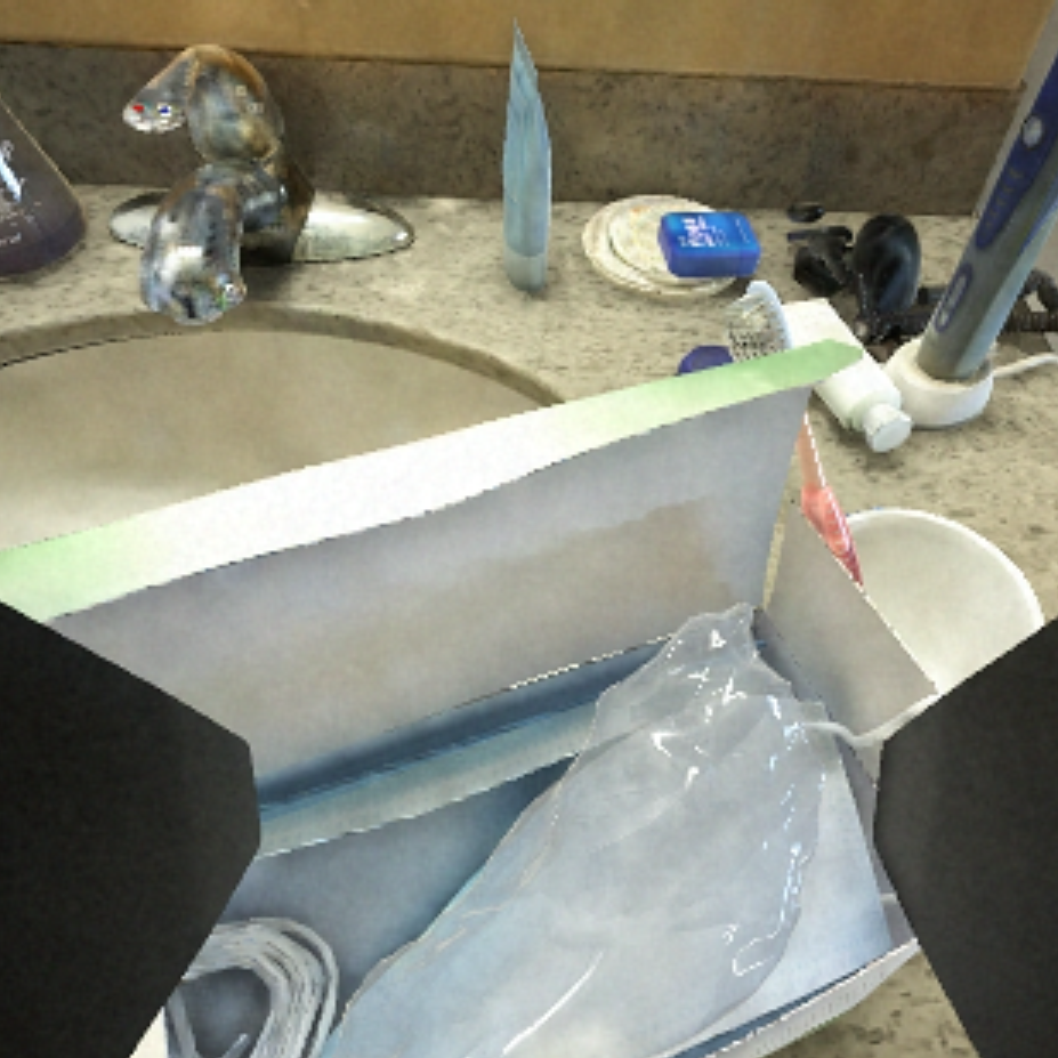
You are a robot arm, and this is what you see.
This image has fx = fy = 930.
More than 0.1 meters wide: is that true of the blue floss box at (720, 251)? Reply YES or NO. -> NO.
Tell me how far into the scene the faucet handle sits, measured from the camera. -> From where the picture was taken, the faucet handle is about 0.44 meters away.
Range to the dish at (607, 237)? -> The camera depth at the dish at (607, 237) is 0.53 meters.
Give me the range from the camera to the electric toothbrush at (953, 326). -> The camera is separated from the electric toothbrush at (953, 326) by 0.43 meters.
